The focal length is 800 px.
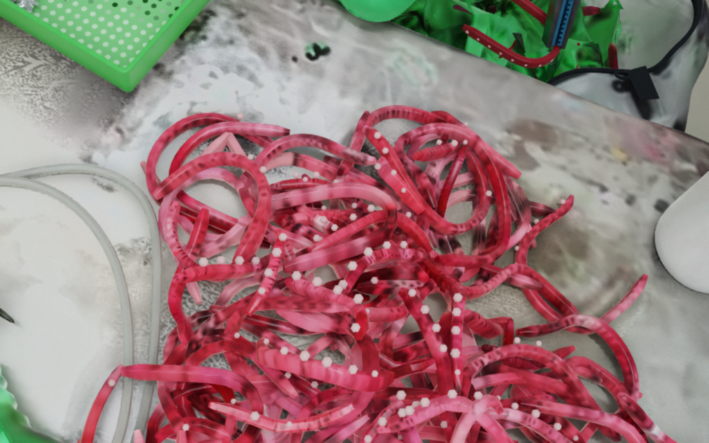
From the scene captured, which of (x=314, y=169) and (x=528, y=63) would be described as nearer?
(x=314, y=169)

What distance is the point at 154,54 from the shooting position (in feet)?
1.708

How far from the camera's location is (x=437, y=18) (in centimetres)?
78.1

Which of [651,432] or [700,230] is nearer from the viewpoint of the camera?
[651,432]

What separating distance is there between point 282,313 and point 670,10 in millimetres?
613

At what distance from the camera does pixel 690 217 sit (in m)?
0.501

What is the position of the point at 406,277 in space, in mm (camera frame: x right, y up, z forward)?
(31, -34, 480)

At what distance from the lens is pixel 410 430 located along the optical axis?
396mm

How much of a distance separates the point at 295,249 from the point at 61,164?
0.505ft

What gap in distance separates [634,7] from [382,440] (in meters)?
0.650

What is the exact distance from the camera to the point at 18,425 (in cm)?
38.3

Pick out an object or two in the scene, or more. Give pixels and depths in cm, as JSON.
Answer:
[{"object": "red strip", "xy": [516, 58], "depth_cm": 66.7}, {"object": "grey cable", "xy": [158, 248], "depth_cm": 47.9}]

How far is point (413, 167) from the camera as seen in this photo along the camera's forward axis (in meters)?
0.508

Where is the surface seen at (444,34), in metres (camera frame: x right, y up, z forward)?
(0.089, 0.184, 0.790)

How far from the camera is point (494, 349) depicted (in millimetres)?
454

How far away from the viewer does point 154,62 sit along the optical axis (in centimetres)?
53.1

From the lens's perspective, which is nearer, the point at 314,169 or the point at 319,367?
the point at 319,367

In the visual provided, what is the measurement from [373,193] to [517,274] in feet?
0.349
